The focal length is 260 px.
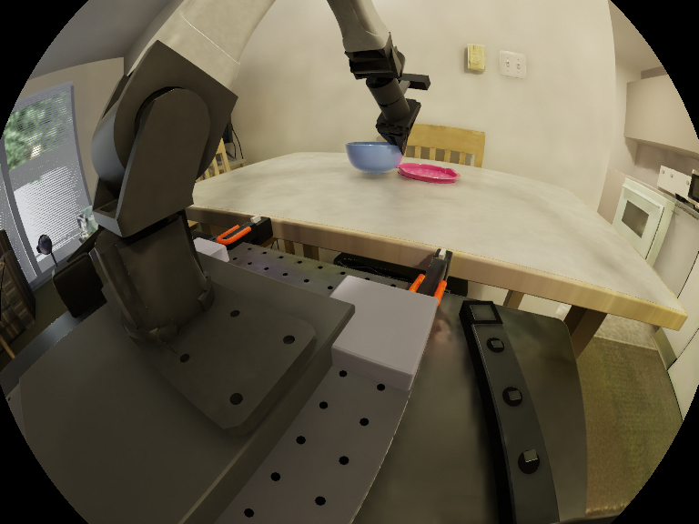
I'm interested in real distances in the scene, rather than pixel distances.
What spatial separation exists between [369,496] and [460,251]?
0.260m

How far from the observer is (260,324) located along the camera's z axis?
128 millimetres

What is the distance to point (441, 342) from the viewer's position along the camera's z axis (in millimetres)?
197

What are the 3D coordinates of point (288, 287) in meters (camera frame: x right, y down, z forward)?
(-0.045, 0.018, 0.182)

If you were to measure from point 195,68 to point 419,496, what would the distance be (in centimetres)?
25.5

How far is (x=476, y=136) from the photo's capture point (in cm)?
82.2

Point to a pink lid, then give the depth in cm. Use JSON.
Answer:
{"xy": [430, 172], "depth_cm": 66.3}

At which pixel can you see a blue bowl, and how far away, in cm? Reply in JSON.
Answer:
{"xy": [385, 162], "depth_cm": 54.2}

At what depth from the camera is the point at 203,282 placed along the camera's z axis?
0.140 meters

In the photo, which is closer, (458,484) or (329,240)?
(458,484)

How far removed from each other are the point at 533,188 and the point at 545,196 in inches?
2.83

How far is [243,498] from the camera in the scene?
7.7 centimetres

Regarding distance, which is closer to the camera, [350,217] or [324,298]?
[324,298]

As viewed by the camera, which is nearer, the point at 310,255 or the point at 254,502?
the point at 254,502

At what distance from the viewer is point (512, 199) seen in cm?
48.2

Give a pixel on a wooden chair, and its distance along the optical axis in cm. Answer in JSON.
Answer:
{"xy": [462, 136], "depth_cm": 85.3}

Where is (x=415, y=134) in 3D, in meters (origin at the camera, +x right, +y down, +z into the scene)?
(0.272, -0.528, 0.938)

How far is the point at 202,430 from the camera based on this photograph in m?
0.086

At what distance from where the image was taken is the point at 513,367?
147mm

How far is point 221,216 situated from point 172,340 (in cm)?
36.3
